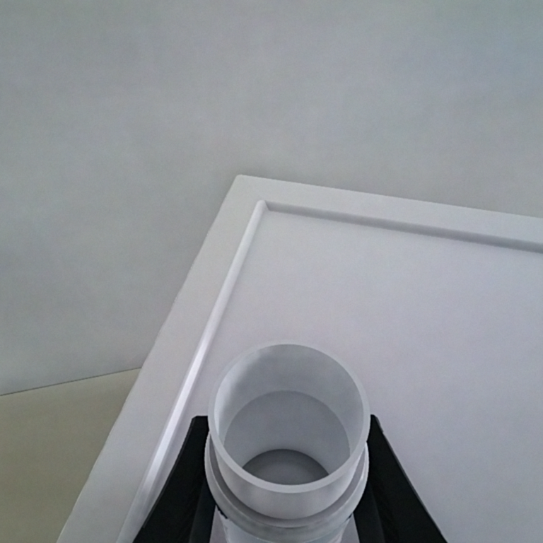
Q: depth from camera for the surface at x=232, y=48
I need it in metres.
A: Somewhere near 0.239 m.
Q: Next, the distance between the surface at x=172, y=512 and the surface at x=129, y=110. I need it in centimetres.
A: Close to 21.9 cm.
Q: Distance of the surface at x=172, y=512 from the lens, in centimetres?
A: Depth: 9.3 cm.
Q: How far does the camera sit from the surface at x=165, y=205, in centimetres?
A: About 30.5 cm from the camera.
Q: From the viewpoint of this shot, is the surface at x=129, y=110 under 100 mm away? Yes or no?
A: No
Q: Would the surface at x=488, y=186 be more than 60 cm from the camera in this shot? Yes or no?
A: No
